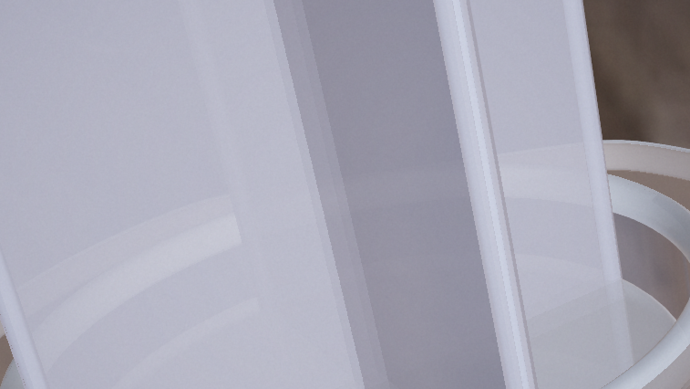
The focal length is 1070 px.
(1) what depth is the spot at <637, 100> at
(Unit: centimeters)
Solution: Approximately 10.9 cm.
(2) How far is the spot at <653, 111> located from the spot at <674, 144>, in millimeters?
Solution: Somewhere around 4 mm.
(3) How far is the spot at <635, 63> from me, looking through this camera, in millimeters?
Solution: I'd say 108 mm.
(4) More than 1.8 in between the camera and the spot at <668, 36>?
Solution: yes
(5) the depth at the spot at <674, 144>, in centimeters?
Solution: Estimated at 11.0 cm.
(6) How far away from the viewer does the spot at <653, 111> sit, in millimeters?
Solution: I'd say 109 mm.
